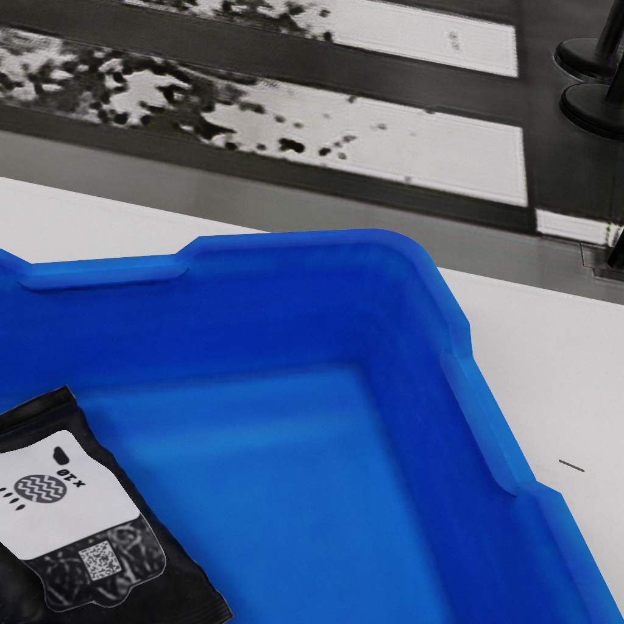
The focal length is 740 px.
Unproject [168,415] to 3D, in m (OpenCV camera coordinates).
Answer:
(-0.074, 0.053, 0.380)

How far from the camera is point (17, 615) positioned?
26.1 cm

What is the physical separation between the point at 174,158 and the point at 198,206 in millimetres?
205

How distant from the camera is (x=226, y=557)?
0.33 meters

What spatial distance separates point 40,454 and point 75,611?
3.07 inches

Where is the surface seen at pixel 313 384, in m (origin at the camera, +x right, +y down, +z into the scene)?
(0.001, 0.040, 0.406)

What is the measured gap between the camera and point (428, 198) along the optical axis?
1868 millimetres

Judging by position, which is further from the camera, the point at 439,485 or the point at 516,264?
the point at 516,264

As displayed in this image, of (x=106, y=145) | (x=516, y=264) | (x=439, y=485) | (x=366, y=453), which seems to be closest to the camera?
(x=439, y=485)

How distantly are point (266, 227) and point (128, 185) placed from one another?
35.1 centimetres

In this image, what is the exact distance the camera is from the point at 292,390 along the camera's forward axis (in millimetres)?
401

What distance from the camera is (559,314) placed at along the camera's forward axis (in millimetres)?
474

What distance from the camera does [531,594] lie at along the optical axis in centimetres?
27.6

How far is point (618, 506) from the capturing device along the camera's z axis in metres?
0.38

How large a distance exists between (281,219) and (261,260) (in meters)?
1.38

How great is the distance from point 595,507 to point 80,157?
5.502 ft

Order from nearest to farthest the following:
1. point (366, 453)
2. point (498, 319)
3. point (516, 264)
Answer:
point (366, 453), point (498, 319), point (516, 264)

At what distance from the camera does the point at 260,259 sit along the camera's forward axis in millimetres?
369

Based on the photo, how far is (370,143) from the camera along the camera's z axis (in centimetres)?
202.2

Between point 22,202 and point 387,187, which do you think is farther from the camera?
point 387,187

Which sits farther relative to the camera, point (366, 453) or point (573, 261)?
point (573, 261)

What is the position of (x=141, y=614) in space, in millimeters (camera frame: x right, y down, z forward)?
(-65, 116, 284)

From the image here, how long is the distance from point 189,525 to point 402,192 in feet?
5.29
